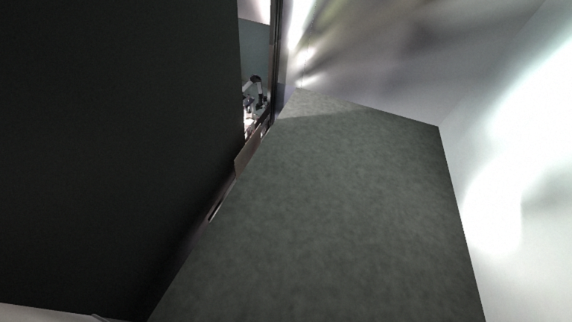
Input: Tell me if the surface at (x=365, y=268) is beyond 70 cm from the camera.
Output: Yes
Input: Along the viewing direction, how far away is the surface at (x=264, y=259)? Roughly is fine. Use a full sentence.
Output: The picture puts the surface at (x=264, y=259) at a depth of 119 cm.
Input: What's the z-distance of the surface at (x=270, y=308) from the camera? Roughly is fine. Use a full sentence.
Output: Seen from the camera, the surface at (x=270, y=308) lies at a depth of 105 cm.
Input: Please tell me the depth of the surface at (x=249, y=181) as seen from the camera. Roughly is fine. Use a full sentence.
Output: Looking through the camera, the surface at (x=249, y=181) is about 153 cm away.
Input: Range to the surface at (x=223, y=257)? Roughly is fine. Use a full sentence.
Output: The z-distance from the camera to the surface at (x=223, y=257) is 118 cm.
